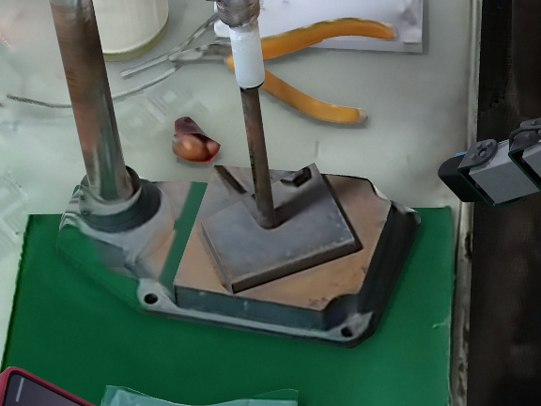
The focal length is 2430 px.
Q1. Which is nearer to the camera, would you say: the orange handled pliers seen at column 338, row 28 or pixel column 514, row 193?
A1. Pretty sure it's pixel column 514, row 193.

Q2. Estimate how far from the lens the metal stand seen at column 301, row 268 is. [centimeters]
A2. I'd estimate 144 cm.

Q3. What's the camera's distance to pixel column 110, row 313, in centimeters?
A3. Maybe 147 cm.

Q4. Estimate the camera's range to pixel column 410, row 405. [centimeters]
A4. 141 cm from the camera.

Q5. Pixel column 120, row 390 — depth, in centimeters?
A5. Looks like 140 cm.

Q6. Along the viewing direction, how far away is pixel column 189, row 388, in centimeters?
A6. 143 cm from the camera.

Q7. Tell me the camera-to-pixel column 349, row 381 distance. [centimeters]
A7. Estimated at 142 cm.

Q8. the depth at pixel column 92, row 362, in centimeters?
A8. About 145 cm from the camera.

